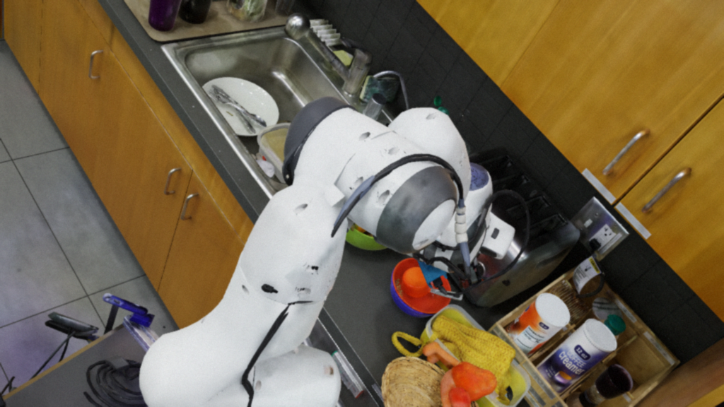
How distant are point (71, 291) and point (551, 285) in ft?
4.86

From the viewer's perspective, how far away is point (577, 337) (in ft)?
4.57

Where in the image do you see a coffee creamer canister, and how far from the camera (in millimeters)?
(597, 343), 1361 millimeters

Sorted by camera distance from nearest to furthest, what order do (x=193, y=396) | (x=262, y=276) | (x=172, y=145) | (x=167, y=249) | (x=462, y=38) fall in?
(x=262, y=276) → (x=193, y=396) → (x=462, y=38) → (x=172, y=145) → (x=167, y=249)

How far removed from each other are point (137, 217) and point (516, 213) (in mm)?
1155

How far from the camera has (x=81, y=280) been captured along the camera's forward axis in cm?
219.3

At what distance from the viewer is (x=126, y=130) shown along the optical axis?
1964 mm

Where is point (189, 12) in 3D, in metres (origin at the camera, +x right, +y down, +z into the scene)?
(-0.451, -0.501, 1.796)

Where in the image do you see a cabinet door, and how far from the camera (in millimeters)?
(150, 215), 2010 millimeters

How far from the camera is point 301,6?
2.09 m

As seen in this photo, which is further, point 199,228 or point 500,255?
point 199,228

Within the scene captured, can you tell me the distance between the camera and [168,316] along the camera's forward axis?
222.4 centimetres

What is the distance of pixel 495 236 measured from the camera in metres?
1.21

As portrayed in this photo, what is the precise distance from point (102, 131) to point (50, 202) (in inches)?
16.04

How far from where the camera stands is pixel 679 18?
1.03 m

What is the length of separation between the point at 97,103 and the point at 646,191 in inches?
63.00

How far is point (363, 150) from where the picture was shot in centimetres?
73.1

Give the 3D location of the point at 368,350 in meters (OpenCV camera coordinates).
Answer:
(0.014, 0.299, 1.391)

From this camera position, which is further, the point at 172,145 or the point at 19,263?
the point at 19,263
